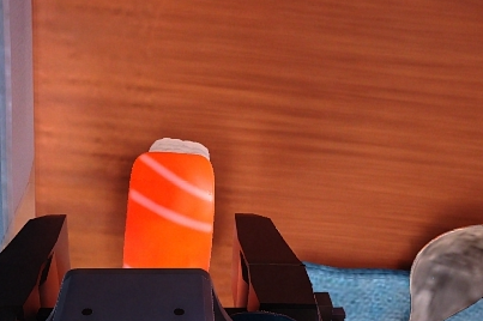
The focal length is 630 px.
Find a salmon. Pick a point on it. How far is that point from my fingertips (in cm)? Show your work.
Where the fingertips would meet: pixel (151, 243), depth ≈ 19.4 cm
Salmon: pixel (177, 213), depth ≈ 19.7 cm
Forward = object depth − fingertip depth = 19.7 − 19.4 = 0.3 cm
Right of the fingertips ≈ 0.8 cm
Down from the fingertips ≈ -0.9 cm
Distance = √(forward² + right² + down²) = √(0.3² + 0.8² + (-0.9)²) = 1.2 cm
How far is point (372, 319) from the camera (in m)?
0.239
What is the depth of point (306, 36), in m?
0.203
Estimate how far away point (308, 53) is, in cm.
20.5
